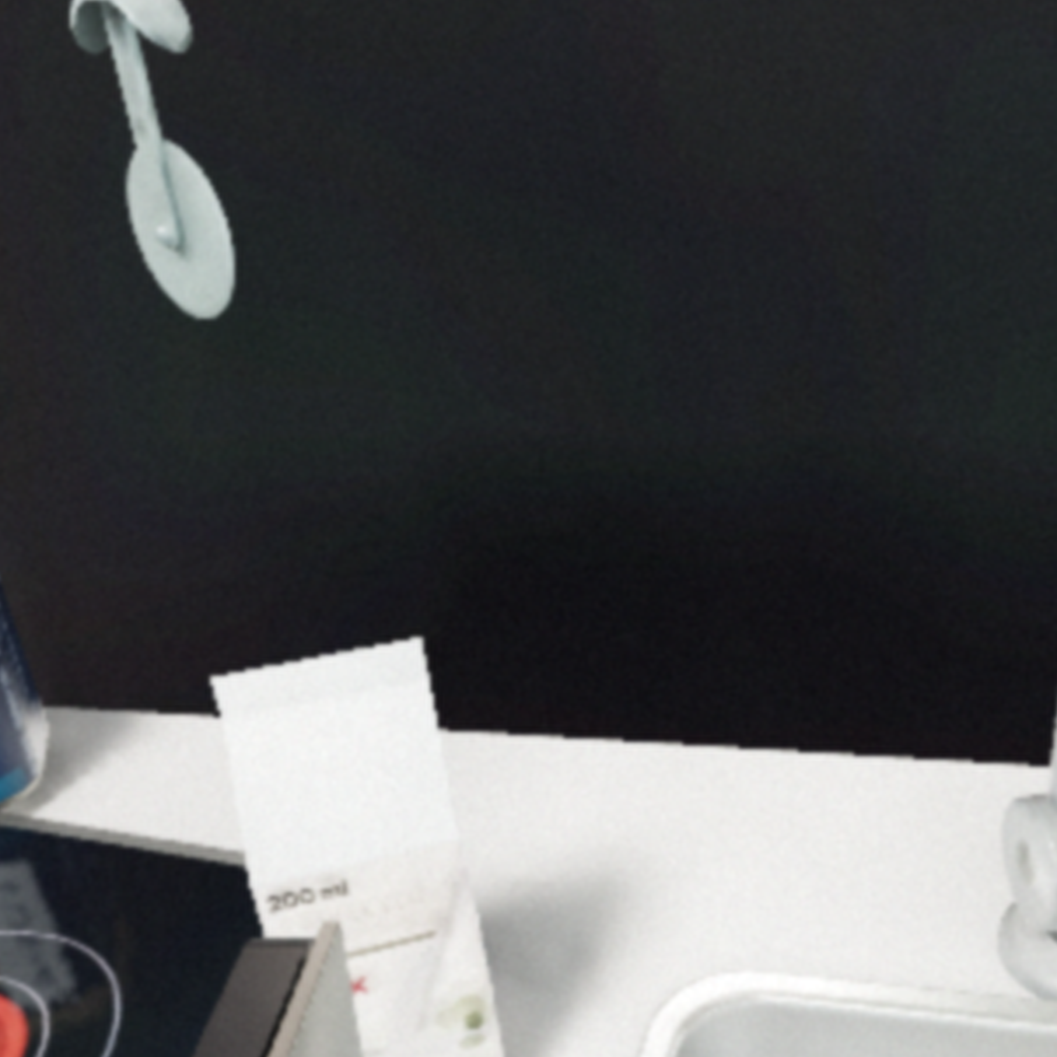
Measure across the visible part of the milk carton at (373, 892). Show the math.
True span: about 3.8 cm
Edges: (259, 916), (468, 873)
Apparent span = sqrt((468 - 259)^2 + (916 - 873)^2) = 213 px
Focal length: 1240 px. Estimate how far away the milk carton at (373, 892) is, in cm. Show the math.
Depth = focal length * true span / apparent span = 1240 * 3.8 / 213 = 22.1 cm
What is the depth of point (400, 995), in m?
0.244
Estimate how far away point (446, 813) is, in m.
0.234
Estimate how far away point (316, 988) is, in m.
0.095
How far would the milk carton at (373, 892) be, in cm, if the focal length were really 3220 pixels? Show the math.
Depth = focal length * true span / apparent span = 3220 * 3.8 / 213 = 57.4 cm
